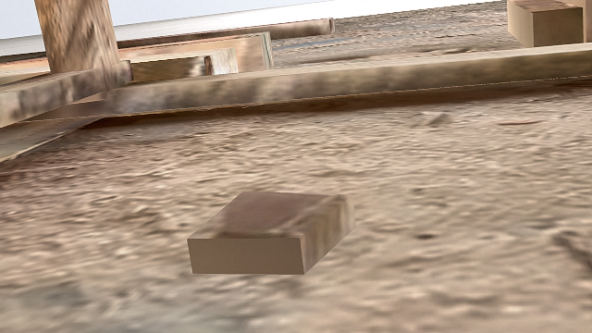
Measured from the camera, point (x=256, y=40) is seven hundred seventy-nine millimetres away.
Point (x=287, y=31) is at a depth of one thousand three hundred twelve millimetres.
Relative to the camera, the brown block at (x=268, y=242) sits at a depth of two hundred twenty-six millimetres.
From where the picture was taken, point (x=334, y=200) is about two hundred fifty-five millimetres away.
